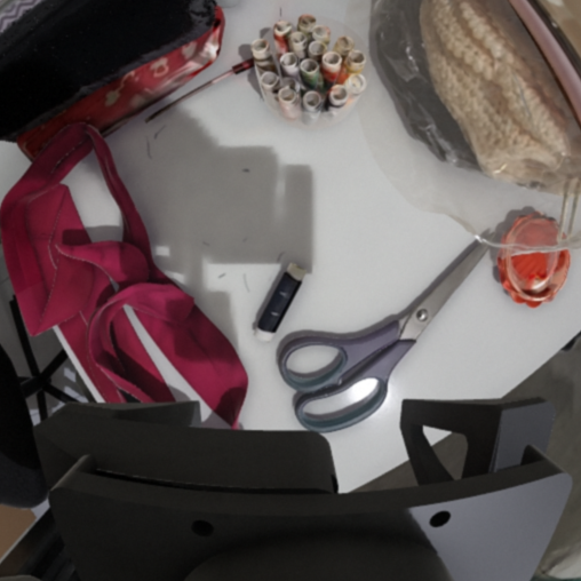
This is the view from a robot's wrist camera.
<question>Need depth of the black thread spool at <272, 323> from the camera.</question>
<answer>~11 inches</answer>
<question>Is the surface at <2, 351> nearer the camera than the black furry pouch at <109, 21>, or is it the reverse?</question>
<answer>the black furry pouch at <109, 21></answer>
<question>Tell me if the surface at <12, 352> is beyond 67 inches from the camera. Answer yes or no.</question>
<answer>no</answer>
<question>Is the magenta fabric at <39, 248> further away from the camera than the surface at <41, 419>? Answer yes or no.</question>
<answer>no</answer>
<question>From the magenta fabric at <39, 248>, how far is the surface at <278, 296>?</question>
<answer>~9 inches</answer>
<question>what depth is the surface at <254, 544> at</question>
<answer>~2 inches</answer>
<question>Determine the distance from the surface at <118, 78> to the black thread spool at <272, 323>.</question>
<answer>~9 inches</answer>
